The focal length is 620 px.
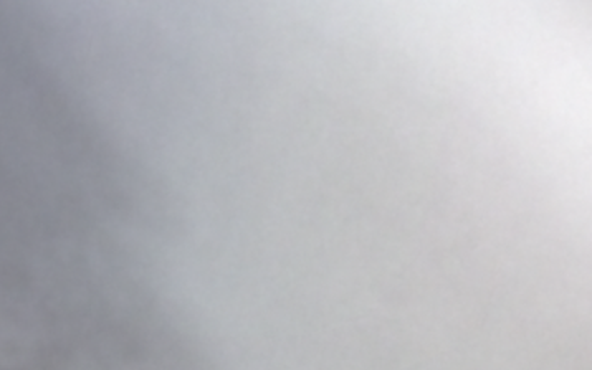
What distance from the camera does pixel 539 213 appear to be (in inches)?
6.69

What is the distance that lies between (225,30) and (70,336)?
0.095 metres

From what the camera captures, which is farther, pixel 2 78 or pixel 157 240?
pixel 157 240

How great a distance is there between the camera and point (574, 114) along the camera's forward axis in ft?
0.513

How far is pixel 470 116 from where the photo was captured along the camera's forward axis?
15.3 cm

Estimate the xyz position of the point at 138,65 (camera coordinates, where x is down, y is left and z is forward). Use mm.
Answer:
(-26, 35, 136)

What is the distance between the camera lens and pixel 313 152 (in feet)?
0.498

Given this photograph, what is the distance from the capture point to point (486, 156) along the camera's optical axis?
159 mm

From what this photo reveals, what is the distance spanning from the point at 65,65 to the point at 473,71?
93 mm

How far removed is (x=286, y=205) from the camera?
0.519 ft

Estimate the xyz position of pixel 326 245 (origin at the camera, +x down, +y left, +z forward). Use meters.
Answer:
(0.016, -0.008, 0.166)

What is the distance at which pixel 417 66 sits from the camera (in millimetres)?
145

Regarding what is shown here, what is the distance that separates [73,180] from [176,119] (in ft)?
0.096

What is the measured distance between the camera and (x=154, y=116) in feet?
0.466

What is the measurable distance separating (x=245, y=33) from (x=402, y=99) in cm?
4.1

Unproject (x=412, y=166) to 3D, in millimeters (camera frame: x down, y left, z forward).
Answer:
(-5, -29, 157)

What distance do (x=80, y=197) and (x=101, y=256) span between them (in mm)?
18

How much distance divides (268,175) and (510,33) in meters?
0.066

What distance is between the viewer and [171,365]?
179 millimetres
